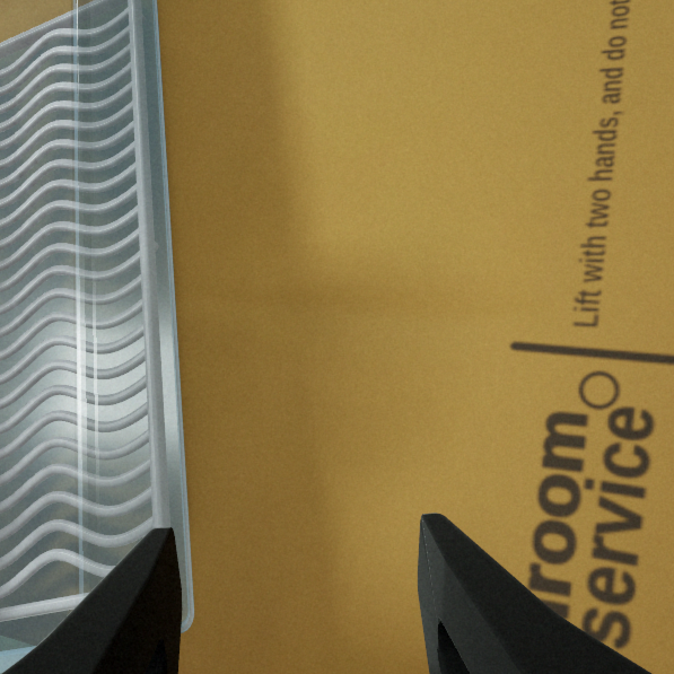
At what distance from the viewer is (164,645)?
0.098 m

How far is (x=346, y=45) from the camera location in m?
0.289

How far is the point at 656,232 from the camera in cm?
22.7

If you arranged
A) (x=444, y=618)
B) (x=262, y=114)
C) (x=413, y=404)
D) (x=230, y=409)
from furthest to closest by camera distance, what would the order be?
(x=262, y=114), (x=230, y=409), (x=413, y=404), (x=444, y=618)

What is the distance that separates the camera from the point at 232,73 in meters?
0.306

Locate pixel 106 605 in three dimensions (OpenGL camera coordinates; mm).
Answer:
(-24, -28, -82)

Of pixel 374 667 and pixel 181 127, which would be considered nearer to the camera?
pixel 374 667

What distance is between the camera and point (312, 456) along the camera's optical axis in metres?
0.245

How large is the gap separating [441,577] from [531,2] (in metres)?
0.229

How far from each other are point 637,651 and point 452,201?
0.141 metres

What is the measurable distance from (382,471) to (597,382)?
0.068m

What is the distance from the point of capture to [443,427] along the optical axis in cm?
23.3

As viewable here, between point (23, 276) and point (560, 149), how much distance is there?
0.204m

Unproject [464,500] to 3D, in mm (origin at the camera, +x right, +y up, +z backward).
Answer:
(37, -47, -224)

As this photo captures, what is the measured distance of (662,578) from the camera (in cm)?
20.0

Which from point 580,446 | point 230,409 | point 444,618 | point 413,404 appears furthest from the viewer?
point 230,409

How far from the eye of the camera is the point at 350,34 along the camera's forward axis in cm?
29.0

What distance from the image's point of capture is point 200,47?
31.6 cm

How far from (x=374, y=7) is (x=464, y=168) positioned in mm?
80

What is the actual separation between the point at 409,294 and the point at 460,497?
66 millimetres

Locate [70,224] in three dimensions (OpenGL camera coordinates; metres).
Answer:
(-0.103, 0.044, -0.300)

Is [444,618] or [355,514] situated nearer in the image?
[444,618]
